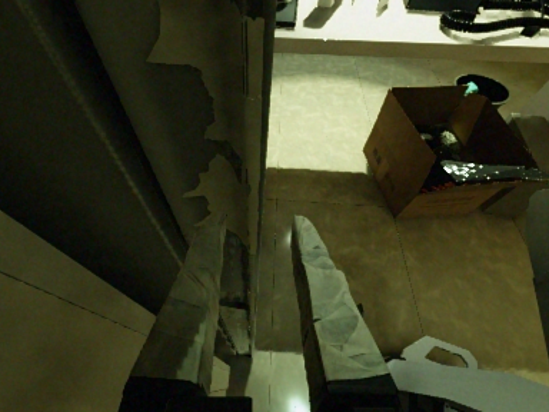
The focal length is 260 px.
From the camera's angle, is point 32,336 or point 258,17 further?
point 32,336

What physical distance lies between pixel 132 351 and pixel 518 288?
158.5 cm

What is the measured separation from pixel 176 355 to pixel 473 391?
1029 millimetres

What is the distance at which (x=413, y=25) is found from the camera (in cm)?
72.6

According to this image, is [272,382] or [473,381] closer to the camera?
[473,381]

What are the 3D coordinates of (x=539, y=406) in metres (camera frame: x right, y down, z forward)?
(0.705, 0.541, 0.774)

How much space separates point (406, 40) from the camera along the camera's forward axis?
2.217 feet

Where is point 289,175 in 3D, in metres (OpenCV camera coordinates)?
(0.073, -0.174, 1.517)

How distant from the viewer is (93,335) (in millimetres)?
141

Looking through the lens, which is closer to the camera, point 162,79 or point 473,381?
point 162,79

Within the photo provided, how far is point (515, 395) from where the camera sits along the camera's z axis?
0.78 meters

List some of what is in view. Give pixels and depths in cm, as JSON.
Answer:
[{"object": "open carton", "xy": [488, 149], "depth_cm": 130.6}]

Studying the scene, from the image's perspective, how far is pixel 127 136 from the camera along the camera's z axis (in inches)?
4.74

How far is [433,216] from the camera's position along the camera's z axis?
1.43 m

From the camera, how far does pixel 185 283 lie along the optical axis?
8.5 centimetres

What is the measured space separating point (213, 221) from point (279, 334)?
1.07m

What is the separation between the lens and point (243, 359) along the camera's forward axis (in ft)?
3.27

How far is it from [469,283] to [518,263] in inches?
11.04
